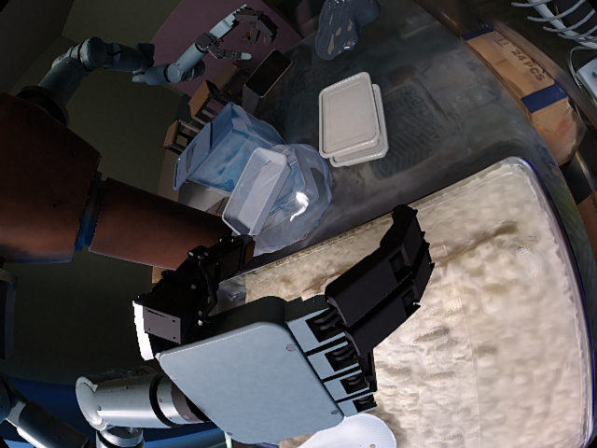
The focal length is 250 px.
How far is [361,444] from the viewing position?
222 mm

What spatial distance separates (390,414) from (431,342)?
104mm

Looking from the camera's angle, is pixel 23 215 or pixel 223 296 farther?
pixel 223 296

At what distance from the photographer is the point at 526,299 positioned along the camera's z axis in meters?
0.17

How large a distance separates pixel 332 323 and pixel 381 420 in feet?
0.70

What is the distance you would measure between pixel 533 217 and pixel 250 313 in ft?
0.95

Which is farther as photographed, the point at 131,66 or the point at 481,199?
the point at 131,66

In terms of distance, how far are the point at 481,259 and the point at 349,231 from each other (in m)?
0.17

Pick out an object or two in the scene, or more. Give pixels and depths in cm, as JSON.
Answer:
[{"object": "phone", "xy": [268, 77], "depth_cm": 63.4}, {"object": "clear plastic container", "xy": [249, 198], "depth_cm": 46.8}, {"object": "stool", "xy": [197, 105], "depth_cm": 134.5}, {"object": "plastic bag", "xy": [355, 13], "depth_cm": 45.3}, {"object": "blue plastic lid", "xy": [201, 151], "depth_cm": 48.5}]

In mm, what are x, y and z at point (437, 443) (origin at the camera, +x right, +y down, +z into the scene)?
(159, 250, 177)

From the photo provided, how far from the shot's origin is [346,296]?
121 mm

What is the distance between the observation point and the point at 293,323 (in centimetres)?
11.7

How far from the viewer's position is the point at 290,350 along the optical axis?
0.12 metres

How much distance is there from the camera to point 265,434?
0.448 feet

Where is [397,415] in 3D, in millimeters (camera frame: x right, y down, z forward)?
(115, 222, 217)

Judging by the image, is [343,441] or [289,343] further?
[343,441]

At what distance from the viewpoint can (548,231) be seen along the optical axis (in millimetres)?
171

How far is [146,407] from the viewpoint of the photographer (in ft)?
0.41
